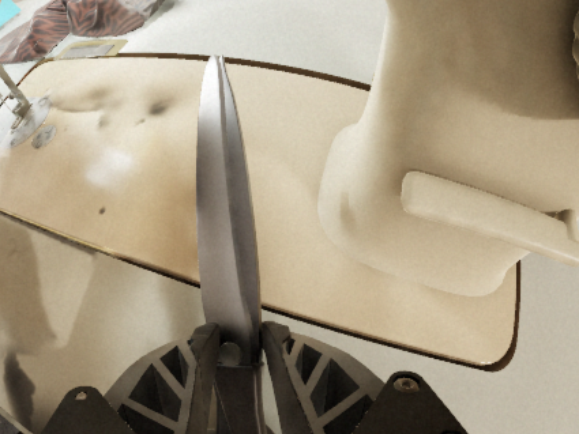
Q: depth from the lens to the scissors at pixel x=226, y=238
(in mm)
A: 115 mm
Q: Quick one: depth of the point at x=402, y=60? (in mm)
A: 87 mm
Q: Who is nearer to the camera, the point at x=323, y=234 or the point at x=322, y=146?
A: the point at x=323, y=234
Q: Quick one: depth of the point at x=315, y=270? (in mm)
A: 165 mm
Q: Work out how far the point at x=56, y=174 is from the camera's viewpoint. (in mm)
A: 186 mm
